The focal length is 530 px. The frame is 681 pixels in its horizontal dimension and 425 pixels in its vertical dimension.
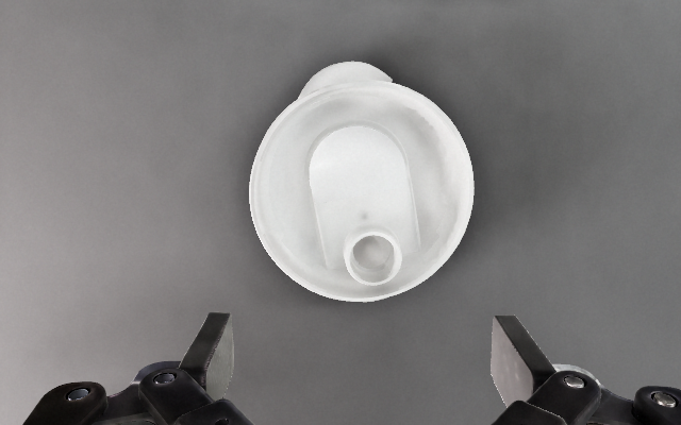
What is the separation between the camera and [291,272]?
210 millimetres

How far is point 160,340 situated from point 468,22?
0.19 m

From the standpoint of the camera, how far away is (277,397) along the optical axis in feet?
0.81

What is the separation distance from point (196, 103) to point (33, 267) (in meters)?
0.10

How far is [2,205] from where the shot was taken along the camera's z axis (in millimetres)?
225

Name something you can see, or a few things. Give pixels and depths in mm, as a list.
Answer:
- plastic mug lid (369, 196): 213 mm

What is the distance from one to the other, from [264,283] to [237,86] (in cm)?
8.4

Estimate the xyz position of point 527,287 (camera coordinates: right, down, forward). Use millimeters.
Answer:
(82, 33, 236)

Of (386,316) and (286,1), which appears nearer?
(286,1)

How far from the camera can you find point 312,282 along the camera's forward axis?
214 millimetres

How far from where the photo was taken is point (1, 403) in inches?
9.78

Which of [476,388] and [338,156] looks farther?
[476,388]

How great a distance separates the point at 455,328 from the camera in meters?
0.24

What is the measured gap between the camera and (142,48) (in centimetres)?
21.0

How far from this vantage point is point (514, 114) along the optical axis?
0.22 meters

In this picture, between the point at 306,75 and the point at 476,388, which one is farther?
the point at 476,388

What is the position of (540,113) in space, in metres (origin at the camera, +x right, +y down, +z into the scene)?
(0.081, -0.040, 0.217)

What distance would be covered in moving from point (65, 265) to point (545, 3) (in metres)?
0.23
